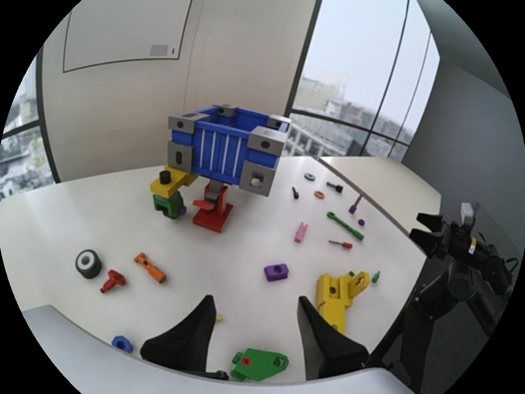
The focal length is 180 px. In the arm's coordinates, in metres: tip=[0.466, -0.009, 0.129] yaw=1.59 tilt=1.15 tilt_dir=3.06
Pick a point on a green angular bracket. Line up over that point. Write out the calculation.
Green angular bracket: at (256, 369)
Spot straight below the gripper: (234, 338)
Error right in the image ≈ 0.027 m
Error up in the image ≈ -0.052 m
Image right, in the arm's axes = (cos(yaw), sin(yaw)) = (cos(1.59), sin(1.59)) = (-0.019, 1.000)
Image up, in the arm's axes = (-sin(yaw), cos(yaw)) = (-1.000, -0.019)
Move = error right · image right + error up · image up = 0.027 · (-0.019, 1.000) + (-0.052) · (-1.000, -0.019) = (0.051, 0.028) m
Goal = tip + move = (0.466, -0.009) + (0.051, 0.028) = (0.517, 0.019) m
Distance to move = √(0.051² + 0.028²) = 0.058 m
Already lined up (within 0.02 m)? 0.058 ≥ 0.02, so no
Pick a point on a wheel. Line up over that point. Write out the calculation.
Wheel: at (88, 261)
Spot straight below the gripper: (234, 338)
Error right in the image ≈ -0.305 m
Error up in the image ≈ 0.058 m
Image right, in the arm's axes = (cos(yaw), sin(yaw)) = (cos(1.59), sin(1.59)) = (-0.019, 1.000)
Image up, in the arm's axes = (-sin(yaw), cos(yaw)) = (-1.000, -0.019)
Move = error right · image right + error up · image up = -0.305 · (-0.019, 1.000) + 0.058 · (-1.000, -0.019) = (-0.052, -0.306) m
Goal = tip + move = (0.466, -0.009) + (-0.052, -0.306) = (0.414, -0.315) m
Distance to move = √((-0.052)² + (-0.306)²) = 0.310 m
Already lined up (within 0.02 m)? 0.310 ≥ 0.02, so no
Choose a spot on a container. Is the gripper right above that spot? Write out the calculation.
Container: at (245, 139)
Spot straight below the gripper: (234, 338)
Error right in the image ≈ -0.032 m, after correcting for the viewing angle (in raw pixels, the point is right of the landing spot)
Error up in the image ≈ 0.257 m
Image right, in the arm's axes = (cos(yaw), sin(yaw)) = (cos(1.59), sin(1.59)) = (-0.019, 1.000)
Image up, in the arm's axes = (-sin(yaw), cos(yaw)) = (-1.000, -0.019)
Move = error right · image right + error up · image up = -0.032 · (-0.019, 1.000) + 0.257 · (-1.000, -0.019) = (-0.256, -0.037) m
Goal = tip + move = (0.466, -0.009) + (-0.256, -0.037) = (0.210, -0.046) m
Distance to move = √((-0.256)² + (-0.037)²) = 0.259 m
Lined up (within 0.02 m)? 0.259 ≥ 0.02, so no
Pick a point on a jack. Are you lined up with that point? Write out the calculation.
Jack: at (215, 202)
Spot straight below the gripper: (234, 338)
Error right in the image ≈ -0.072 m
Error up in the image ≈ 0.254 m
Image right, in the arm's axes = (cos(yaw), sin(yaw)) = (cos(1.59), sin(1.59)) = (-0.019, 1.000)
Image up, in the arm's axes = (-sin(yaw), cos(yaw)) = (-1.000, -0.019)
Move = error right · image right + error up · image up = -0.072 · (-0.019, 1.000) + 0.254 · (-1.000, -0.019) = (-0.253, -0.077) m
Goal = tip + move = (0.466, -0.009) + (-0.253, -0.077) = (0.213, -0.086) m
Distance to move = √((-0.253)² + (-0.077)²) = 0.264 m
Lined up (within 0.02 m)? 0.264 ≥ 0.02, so no
